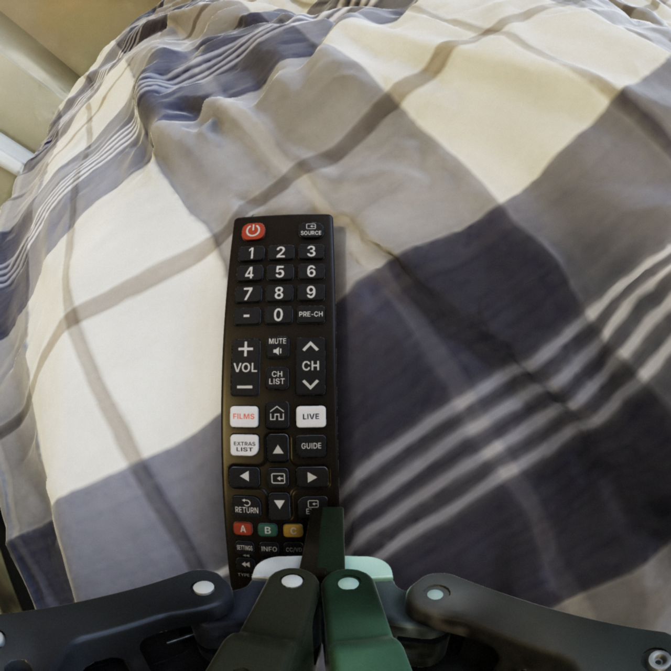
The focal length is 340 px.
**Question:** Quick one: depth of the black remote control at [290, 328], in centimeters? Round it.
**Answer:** 12 cm

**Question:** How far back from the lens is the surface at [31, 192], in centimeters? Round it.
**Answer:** 27 cm

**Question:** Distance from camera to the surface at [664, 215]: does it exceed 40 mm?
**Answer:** Yep

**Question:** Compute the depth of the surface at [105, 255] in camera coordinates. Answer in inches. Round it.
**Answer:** 6 in

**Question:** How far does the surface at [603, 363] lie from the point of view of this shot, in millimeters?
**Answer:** 94 mm

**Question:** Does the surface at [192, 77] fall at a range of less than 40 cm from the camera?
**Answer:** Yep

